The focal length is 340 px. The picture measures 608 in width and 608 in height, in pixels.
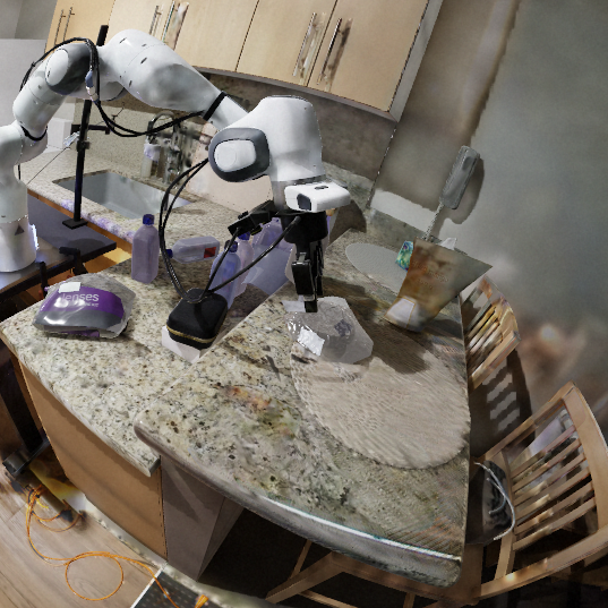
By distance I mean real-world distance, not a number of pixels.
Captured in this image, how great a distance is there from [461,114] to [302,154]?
3.201 feet

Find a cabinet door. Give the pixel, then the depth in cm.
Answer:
[349, 46], 82.3 cm

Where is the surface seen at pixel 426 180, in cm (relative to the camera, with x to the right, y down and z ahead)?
(47.7, -48.1, 120.4)

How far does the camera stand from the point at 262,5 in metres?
0.83

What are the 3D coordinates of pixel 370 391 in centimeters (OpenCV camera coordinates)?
(11.7, 15.1, 57.0)

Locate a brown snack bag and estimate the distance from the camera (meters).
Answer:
[429, 291], 0.759 meters

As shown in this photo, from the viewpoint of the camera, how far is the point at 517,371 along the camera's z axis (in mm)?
1353

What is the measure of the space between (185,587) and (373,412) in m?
1.02

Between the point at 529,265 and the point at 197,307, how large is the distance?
4.119ft

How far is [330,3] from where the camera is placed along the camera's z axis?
77.0 cm

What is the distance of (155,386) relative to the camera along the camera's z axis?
0.57 metres

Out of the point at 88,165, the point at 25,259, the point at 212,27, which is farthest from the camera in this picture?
the point at 88,165

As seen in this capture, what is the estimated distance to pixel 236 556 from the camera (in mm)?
1007

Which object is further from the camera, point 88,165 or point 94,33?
point 88,165

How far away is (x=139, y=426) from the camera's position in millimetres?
383

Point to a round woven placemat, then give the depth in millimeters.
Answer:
(384, 400), 561 millimeters

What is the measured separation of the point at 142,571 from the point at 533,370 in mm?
1831

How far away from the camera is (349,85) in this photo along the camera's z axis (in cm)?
87.9

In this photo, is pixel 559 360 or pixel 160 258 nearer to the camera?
pixel 160 258

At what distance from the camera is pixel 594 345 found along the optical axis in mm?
1150

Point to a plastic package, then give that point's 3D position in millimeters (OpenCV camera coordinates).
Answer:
(99, 302), at (-425, -5, 616)
